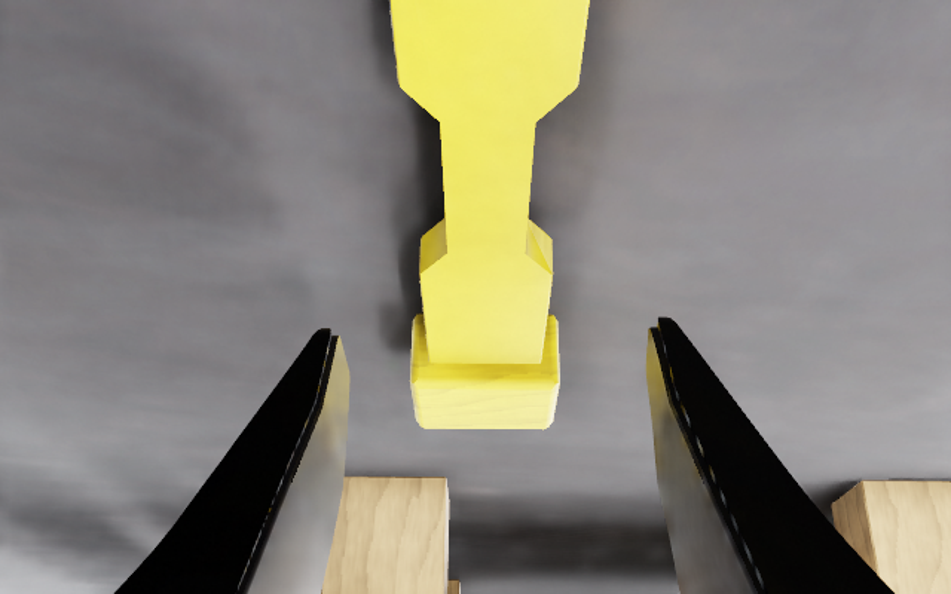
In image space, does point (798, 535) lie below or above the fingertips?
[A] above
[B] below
B
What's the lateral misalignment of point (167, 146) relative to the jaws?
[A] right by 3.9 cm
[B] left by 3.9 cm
B
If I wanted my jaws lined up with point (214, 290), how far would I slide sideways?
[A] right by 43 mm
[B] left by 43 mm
B
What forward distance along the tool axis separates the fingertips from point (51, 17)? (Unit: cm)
0.7 cm
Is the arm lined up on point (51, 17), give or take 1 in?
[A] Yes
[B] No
B
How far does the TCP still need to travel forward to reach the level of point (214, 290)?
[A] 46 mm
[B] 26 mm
B
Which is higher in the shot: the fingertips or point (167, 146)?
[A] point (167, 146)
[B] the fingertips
A
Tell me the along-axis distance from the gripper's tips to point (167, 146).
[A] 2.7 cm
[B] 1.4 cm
B
